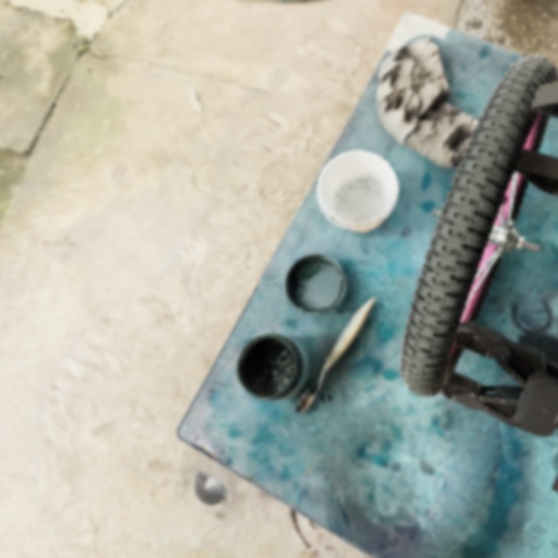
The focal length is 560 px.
depth reading for the dark jar lid @ <309, 294> (centimeters): 84.5
the dark green jar @ <276, 372>/the dirty grey rag @ <414, 78> farther from lens: dirty grey rag
the plastic tub @ <355, 206> span across (centimeters): 11.7
the dark green jar @ <276, 372> width (centimeters): 9.6
